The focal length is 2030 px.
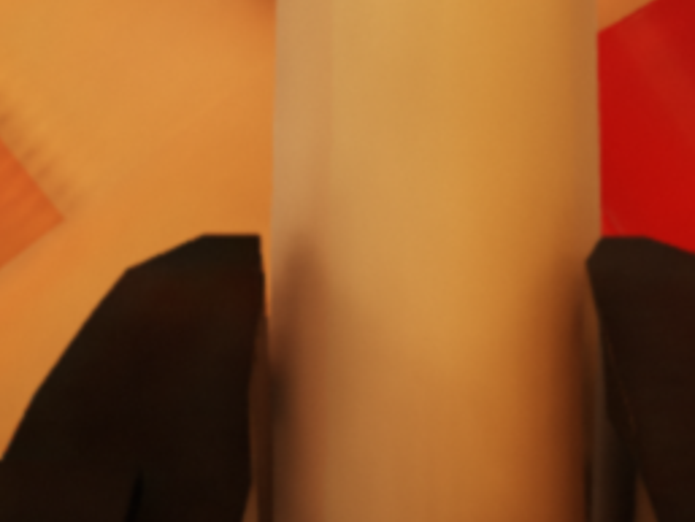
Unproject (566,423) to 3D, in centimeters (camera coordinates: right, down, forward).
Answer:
(1.8, 1.3, 16.6)

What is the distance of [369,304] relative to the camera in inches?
6.50

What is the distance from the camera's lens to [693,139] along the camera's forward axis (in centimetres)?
24.1

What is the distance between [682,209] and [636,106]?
14 millimetres

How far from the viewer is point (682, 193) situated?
239 millimetres

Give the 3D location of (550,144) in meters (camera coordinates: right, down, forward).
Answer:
(0.017, -0.010, 0.170)

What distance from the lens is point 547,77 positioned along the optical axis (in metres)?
0.171

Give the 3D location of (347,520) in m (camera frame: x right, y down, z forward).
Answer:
(0.000, 0.021, 0.162)

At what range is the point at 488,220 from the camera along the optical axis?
166 millimetres

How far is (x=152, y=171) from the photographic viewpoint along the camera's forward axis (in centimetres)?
25.0

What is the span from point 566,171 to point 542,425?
0.88 inches

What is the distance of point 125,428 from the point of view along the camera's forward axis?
0.143 meters

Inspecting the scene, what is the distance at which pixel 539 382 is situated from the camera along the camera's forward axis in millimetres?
165

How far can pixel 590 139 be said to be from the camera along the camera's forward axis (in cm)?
17.6
